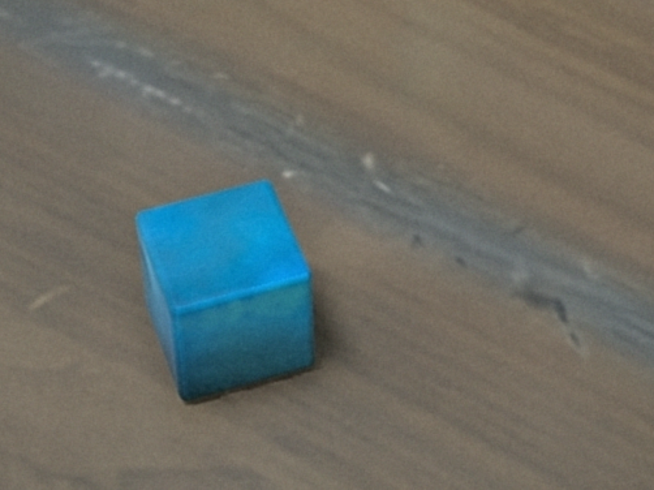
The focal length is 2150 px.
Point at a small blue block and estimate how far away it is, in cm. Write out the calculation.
Position in the image: (231, 284)
Edges: (203, 195), (254, 382)
Size in the image = √((254 - 203)² + (382 - 195)²) = 194 px
Physical size ≈ 3.9 cm
Depth = focal length × physical size / size in the image = 2150 × 3.9 / 194 = 43.2 cm
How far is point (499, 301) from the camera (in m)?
0.451
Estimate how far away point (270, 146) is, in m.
0.485
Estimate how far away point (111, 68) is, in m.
0.504
